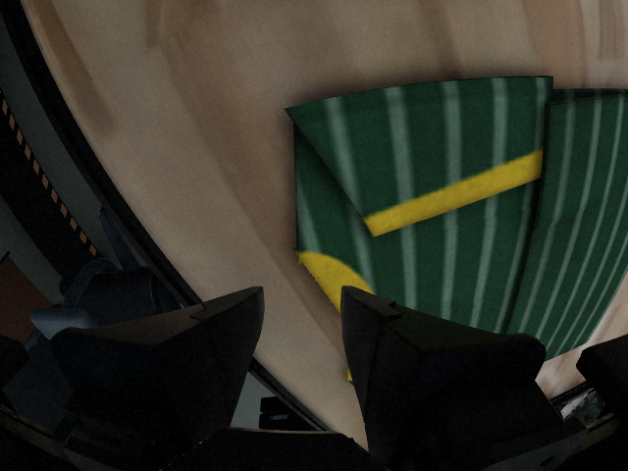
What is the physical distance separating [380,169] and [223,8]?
0.330ft

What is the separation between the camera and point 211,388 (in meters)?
0.065

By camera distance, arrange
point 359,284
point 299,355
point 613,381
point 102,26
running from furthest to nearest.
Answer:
1. point 299,355
2. point 359,284
3. point 102,26
4. point 613,381

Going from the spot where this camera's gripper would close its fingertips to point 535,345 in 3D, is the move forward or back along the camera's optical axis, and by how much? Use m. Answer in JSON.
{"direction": "back", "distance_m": 0.075}

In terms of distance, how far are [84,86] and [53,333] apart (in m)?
0.858

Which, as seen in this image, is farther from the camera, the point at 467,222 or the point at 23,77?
the point at 23,77

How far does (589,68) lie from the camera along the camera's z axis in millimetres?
106

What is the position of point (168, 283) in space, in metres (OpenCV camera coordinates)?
(-0.099, 0.032, 0.193)

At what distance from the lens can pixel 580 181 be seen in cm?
13.6

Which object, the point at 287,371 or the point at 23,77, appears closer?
the point at 287,371

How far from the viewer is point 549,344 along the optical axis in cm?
24.8

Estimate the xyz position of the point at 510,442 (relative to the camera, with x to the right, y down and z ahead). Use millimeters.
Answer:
(28, 30, 31)

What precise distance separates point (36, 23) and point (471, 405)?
22.7 centimetres

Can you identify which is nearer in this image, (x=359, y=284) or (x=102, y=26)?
(x=102, y=26)

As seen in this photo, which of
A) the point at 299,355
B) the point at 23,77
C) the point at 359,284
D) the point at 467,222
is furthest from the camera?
the point at 23,77

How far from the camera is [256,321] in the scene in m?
0.102

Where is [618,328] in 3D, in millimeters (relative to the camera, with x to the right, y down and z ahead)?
(435, 132, 275)

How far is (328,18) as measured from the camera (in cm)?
10.6

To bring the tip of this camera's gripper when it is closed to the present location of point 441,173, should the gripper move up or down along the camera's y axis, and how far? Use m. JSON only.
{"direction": "up", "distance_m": 0.052}

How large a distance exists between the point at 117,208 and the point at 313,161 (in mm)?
123

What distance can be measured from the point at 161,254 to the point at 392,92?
160 millimetres

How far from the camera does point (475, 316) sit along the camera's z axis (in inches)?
8.37

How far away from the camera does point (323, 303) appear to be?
20.4cm

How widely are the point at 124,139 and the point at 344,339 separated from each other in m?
0.141

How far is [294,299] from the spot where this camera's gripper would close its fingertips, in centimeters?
8.5

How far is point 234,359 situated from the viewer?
8.1 centimetres

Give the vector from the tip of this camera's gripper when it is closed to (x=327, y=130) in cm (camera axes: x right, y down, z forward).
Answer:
(1.0, -6.7, 0.8)
